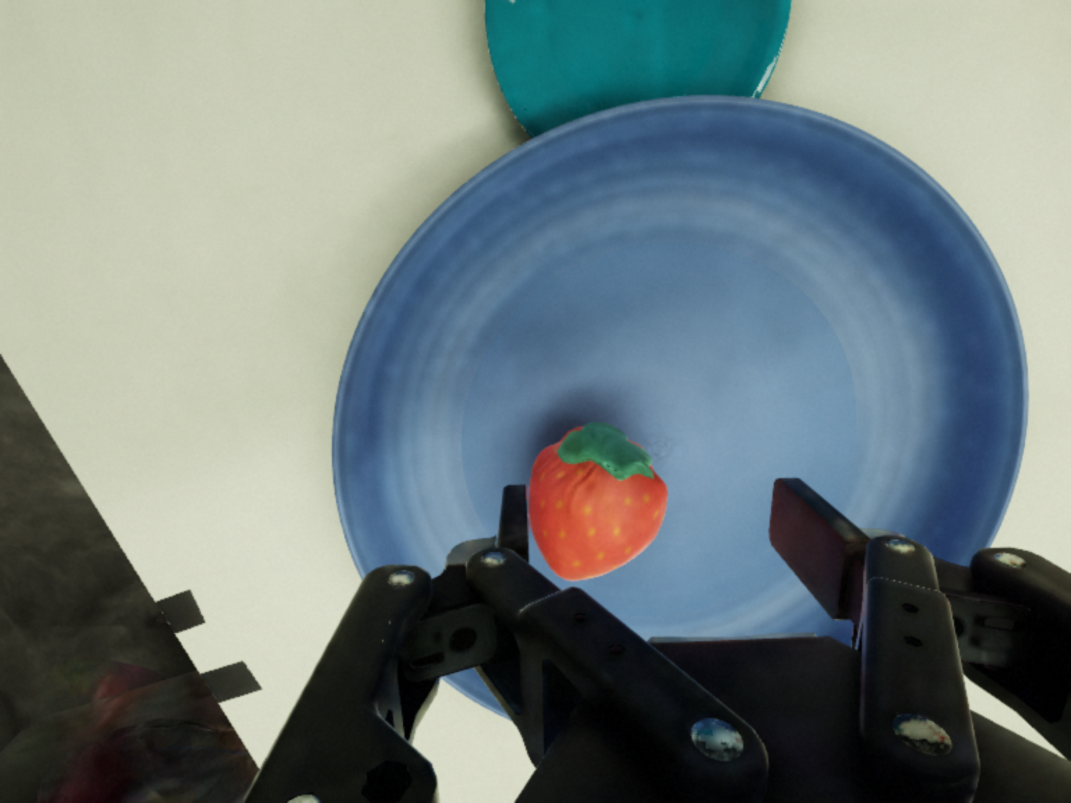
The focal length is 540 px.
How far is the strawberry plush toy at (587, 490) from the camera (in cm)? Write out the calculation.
Actual size ≈ 4.9 cm
Edges: (560, 440), (627, 562)
Size in pixels = √((627 − 560)² + (562 − 440)²) = 139 px
Distance from the camera = focal length × actual size ÷ size in pixels = 540 × 4.9 ÷ 139 = 19.0 cm
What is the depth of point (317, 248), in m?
0.207
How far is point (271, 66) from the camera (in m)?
0.190
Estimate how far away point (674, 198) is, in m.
0.199
